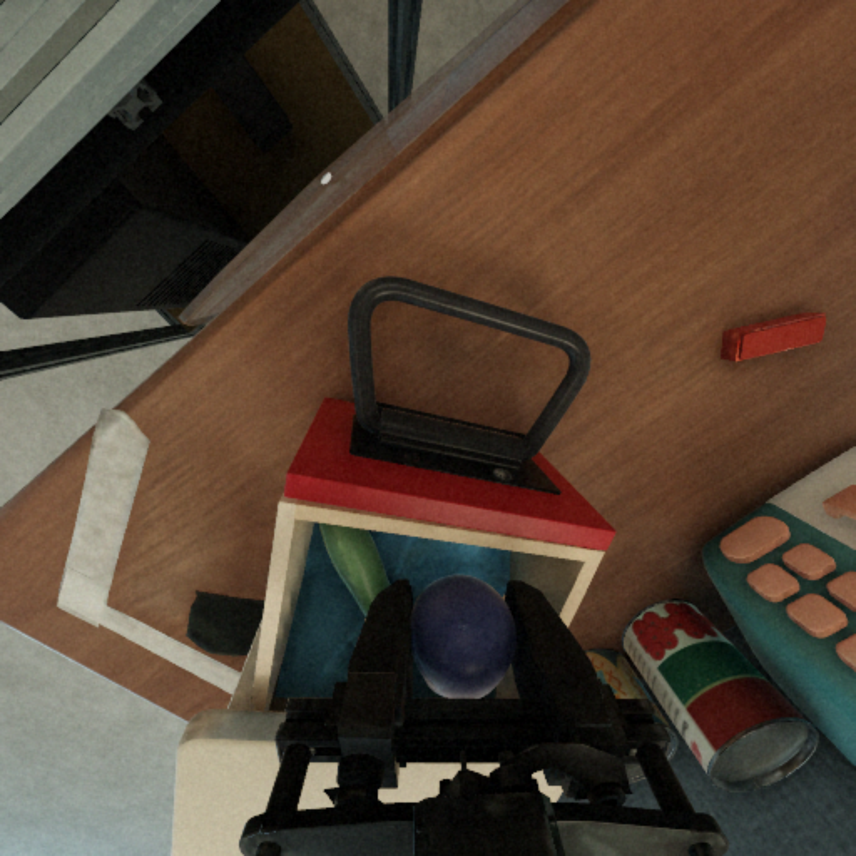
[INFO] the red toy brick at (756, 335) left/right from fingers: 158 mm right.
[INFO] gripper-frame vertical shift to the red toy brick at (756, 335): 91 mm up.
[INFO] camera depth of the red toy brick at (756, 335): 185 mm.
